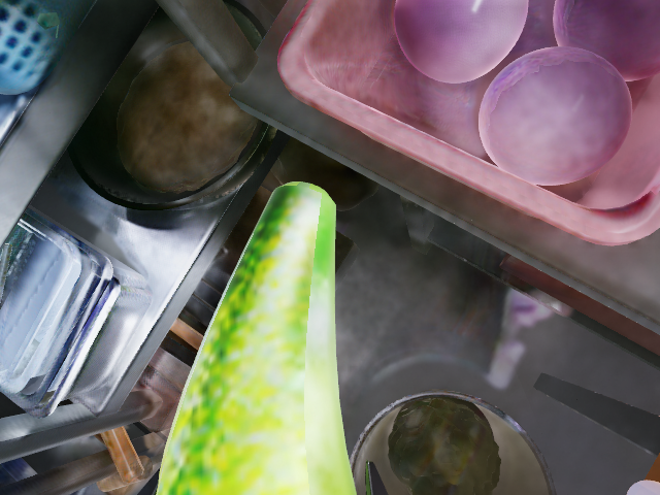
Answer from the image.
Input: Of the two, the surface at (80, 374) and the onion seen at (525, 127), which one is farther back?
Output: the surface at (80, 374)
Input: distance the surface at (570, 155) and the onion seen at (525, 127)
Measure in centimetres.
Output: ~2.5 centimetres
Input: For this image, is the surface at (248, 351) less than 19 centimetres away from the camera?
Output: yes
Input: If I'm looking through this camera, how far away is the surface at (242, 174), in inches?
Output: ~21.0 inches
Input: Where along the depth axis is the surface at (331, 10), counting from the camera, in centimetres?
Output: ~24.8 centimetres
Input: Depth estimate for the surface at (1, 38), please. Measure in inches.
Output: ~9.7 inches
